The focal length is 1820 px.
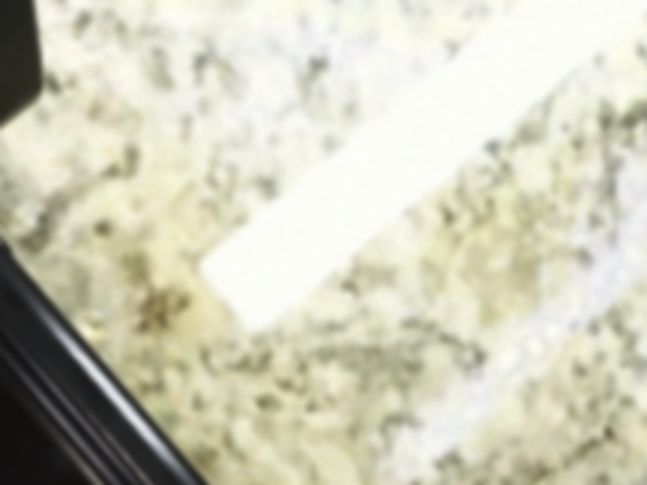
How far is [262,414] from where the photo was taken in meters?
0.627

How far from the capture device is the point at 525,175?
2.210ft

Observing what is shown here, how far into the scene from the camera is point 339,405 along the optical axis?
0.635 meters

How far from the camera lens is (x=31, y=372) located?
546 millimetres

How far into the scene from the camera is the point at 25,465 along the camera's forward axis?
54.3 cm

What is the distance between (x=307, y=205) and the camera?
25.57 inches

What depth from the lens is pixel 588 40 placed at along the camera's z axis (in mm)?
694

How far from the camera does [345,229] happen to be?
0.651 metres
